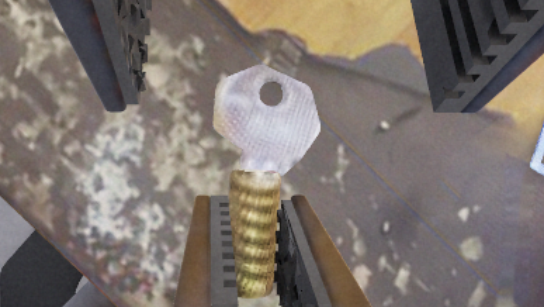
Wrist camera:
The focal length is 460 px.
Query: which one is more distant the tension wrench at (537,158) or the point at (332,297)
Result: I think the tension wrench at (537,158).
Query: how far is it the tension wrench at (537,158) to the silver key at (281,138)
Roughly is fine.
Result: Just about 0.17 m.
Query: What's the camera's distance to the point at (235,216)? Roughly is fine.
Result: The depth is 0.10 m.
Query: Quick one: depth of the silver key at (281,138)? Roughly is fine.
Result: Around 0.11 m.
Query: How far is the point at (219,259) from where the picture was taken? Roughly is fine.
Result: Somewhere near 0.08 m.
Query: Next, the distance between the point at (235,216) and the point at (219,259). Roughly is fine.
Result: Straight line: 0.03 m.
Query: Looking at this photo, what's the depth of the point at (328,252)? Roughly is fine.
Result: 0.08 m.
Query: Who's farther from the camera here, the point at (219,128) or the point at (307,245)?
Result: The point at (219,128), by depth.
